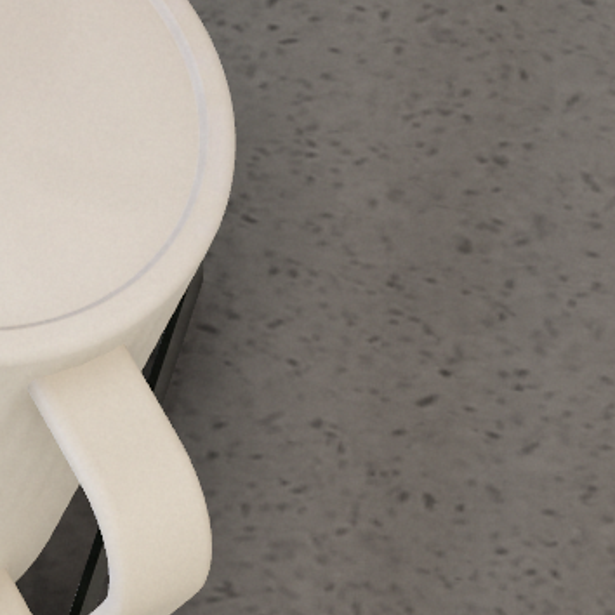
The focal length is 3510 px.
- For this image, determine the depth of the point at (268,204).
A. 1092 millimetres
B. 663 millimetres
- B.
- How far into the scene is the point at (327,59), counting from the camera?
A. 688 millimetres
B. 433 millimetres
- A.
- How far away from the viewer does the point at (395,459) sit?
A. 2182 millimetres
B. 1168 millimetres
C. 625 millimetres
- C.
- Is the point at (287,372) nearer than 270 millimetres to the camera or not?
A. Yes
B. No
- B.
